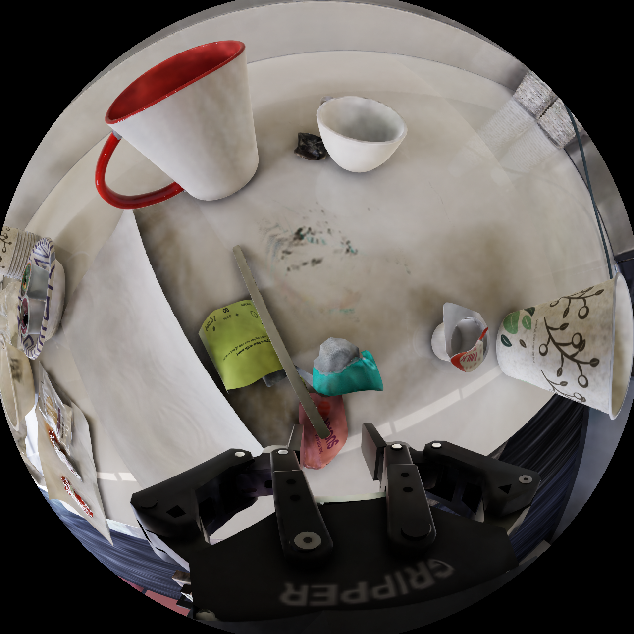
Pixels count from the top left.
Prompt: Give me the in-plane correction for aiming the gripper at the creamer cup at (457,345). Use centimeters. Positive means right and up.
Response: [9.6, 5.7]

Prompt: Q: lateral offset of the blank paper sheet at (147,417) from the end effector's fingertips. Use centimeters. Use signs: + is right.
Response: -15.3

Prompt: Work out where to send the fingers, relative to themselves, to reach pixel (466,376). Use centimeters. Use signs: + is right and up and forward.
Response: [10.9, 3.1, 1.3]

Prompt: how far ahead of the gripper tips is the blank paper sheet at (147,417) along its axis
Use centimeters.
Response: 0.8

